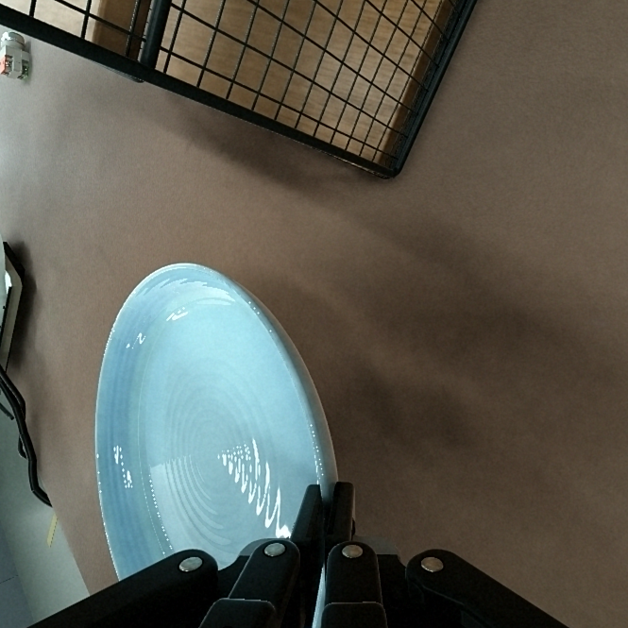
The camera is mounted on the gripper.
gripper advance to level with the black wire shelf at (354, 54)	9.0cm
up/down move to align with the black wire shelf (tool frame)	up 21.2cm
the black wire shelf lateral position vs fingertips	right 0.5cm
